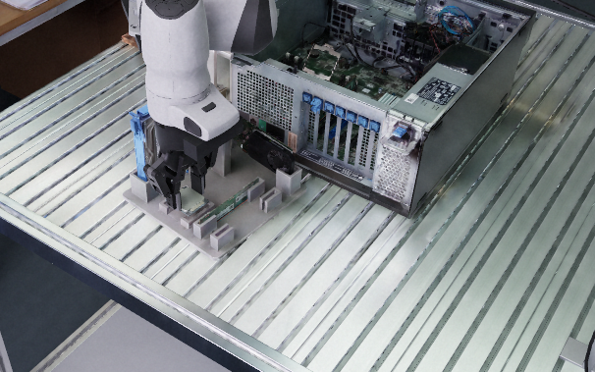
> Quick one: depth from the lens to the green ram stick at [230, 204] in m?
1.22
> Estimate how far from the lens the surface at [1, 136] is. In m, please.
1.35
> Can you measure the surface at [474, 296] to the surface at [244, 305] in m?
0.33
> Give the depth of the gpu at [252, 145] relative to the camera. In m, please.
1.27
